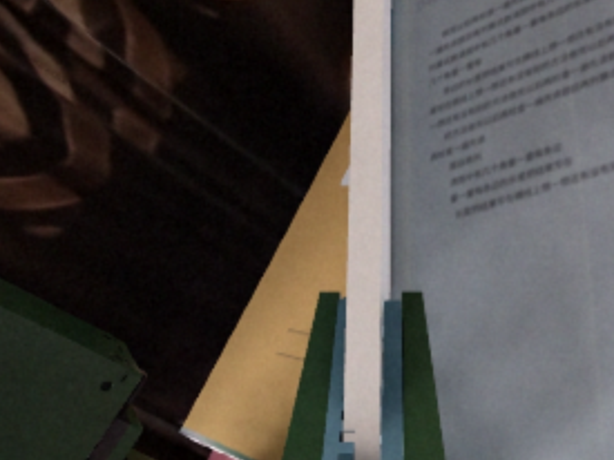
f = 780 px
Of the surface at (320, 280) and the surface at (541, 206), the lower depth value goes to the surface at (541, 206).
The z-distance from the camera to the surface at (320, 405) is 10.8 centimetres.
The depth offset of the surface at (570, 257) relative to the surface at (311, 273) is -17.0 centimetres.
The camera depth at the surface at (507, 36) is 31.0 centimetres.
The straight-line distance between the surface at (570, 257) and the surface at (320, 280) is 18.0 centimetres.
